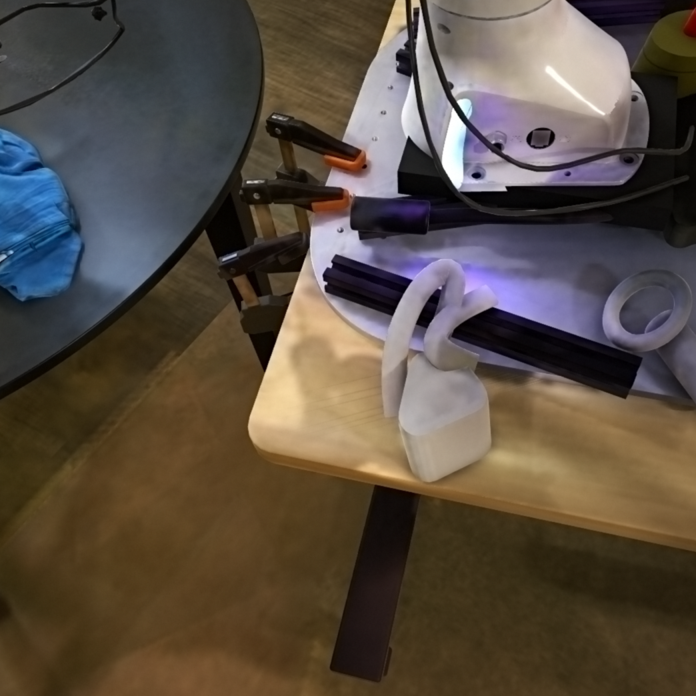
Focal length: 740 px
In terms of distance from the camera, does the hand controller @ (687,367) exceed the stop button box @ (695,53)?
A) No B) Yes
A

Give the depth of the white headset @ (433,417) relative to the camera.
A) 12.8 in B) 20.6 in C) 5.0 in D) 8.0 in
B

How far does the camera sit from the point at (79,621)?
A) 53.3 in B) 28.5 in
A

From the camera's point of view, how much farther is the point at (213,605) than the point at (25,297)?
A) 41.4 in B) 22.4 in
B

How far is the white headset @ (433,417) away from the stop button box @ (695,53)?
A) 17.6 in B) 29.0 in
A

